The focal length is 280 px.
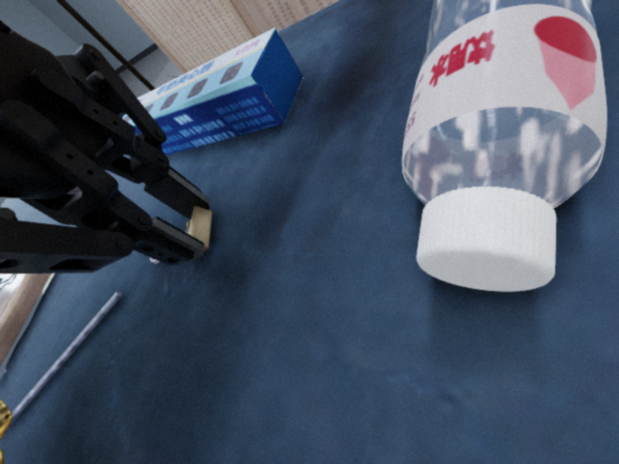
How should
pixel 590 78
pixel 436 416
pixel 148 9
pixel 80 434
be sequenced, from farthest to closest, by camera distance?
pixel 148 9
pixel 80 434
pixel 436 416
pixel 590 78

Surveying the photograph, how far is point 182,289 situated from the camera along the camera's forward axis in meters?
0.183

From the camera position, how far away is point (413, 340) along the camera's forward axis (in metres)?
0.103

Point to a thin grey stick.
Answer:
(67, 355)

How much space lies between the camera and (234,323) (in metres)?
0.148

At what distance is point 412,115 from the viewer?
93 millimetres

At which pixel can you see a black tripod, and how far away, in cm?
(139,77), 98.0 cm

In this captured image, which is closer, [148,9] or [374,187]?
[374,187]

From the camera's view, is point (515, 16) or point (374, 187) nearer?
point (515, 16)

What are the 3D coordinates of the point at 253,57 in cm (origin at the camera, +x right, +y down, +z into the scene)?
(-3.9, -12.2, 19.5)

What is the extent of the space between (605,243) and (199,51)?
1330 mm

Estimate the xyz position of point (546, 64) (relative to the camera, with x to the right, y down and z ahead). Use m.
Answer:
(0.058, -0.041, 0.068)

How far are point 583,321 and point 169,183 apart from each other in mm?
202

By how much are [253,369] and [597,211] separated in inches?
5.77

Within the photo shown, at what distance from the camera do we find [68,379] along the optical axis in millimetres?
197

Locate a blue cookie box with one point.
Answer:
(224, 81)

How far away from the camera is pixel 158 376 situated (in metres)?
0.157

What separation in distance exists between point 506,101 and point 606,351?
0.075m

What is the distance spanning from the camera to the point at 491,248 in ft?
0.209

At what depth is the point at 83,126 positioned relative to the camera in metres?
0.134
